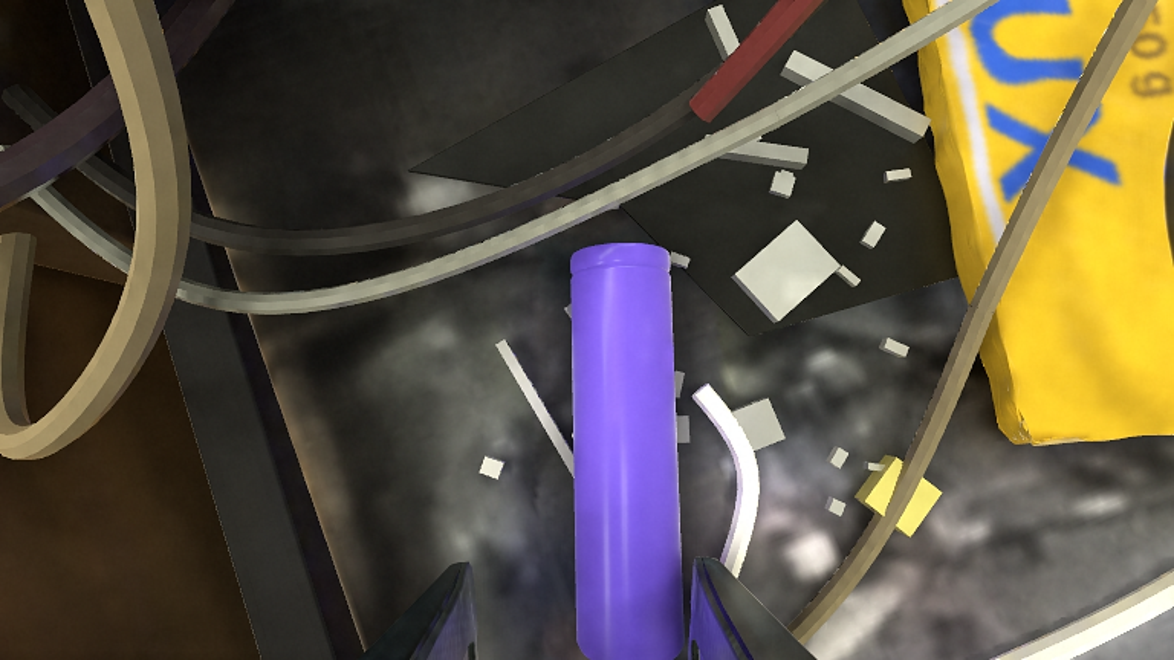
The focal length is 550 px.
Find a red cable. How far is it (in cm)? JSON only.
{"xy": [775, 35], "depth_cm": 6.7}
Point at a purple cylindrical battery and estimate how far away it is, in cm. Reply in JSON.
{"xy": [625, 471], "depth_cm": 8.7}
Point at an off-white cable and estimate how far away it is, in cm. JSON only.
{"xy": [485, 252], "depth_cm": 7.9}
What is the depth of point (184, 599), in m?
0.120
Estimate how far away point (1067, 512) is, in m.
0.103
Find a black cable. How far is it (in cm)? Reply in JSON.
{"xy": [447, 219], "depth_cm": 8.1}
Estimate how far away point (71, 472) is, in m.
0.109
